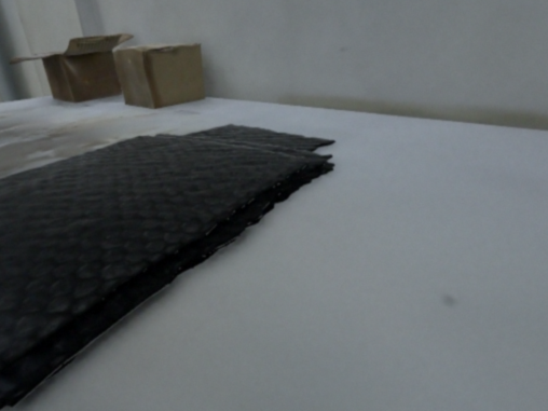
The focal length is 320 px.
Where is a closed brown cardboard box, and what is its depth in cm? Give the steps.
Position in the image: (145, 86)
Edges: (118, 78), (202, 72)
Size in the image = √((202 - 118)² + (78 - 72)²) = 84 px
Actual size ≈ 16.1 cm
Distance from the camera = focal length · actual size / size in the image = 320 · 16.1 / 84 = 61.3 cm
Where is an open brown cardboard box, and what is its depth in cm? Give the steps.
Position in the image: (70, 80)
Edges: (70, 39), (78, 102)
Size in the image = √((78 - 70)² + (102 - 39)²) = 64 px
Actual size ≈ 13.9 cm
Distance from the camera = focal length · actual size / size in the image = 320 · 13.9 / 64 = 69.5 cm
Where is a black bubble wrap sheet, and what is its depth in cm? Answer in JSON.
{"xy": [104, 209], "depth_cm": 20.2}
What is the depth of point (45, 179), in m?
0.252
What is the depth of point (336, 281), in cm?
15.3
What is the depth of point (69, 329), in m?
0.125
